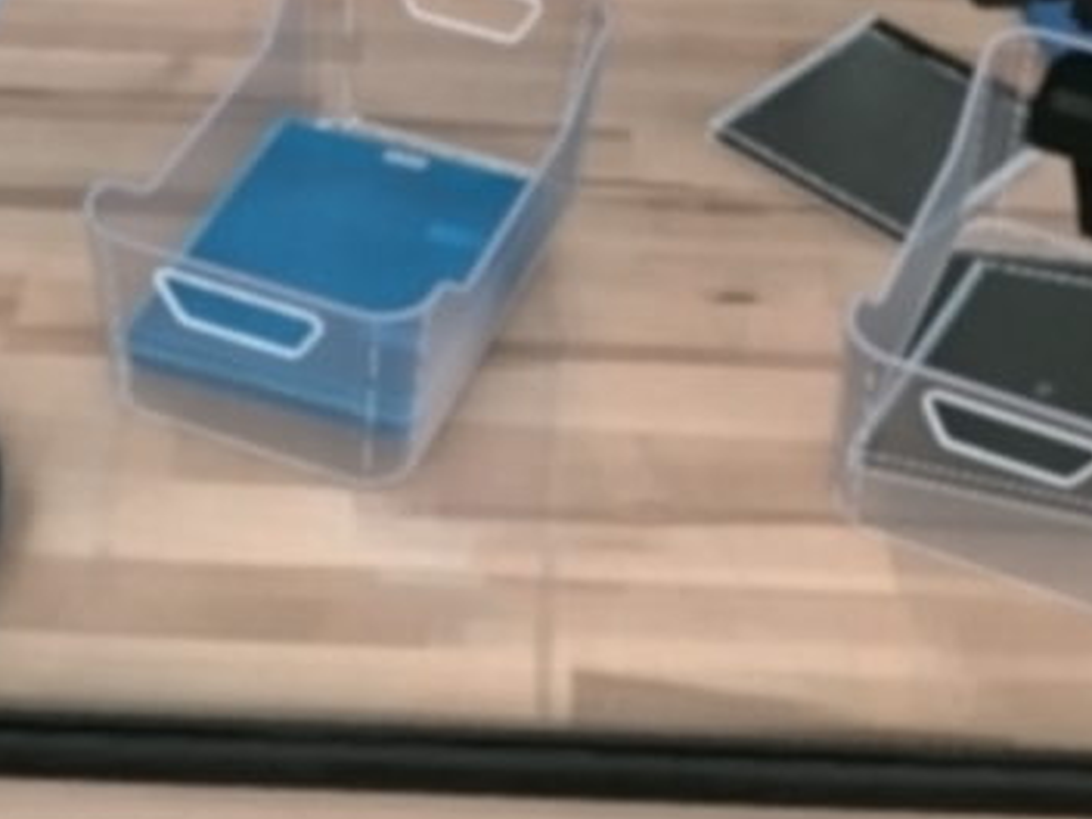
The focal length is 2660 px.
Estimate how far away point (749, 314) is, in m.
1.24
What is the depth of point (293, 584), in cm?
108.8
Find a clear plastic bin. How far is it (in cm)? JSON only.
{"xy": [404, 63], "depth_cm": 130.5}
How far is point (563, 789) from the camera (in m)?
1.01
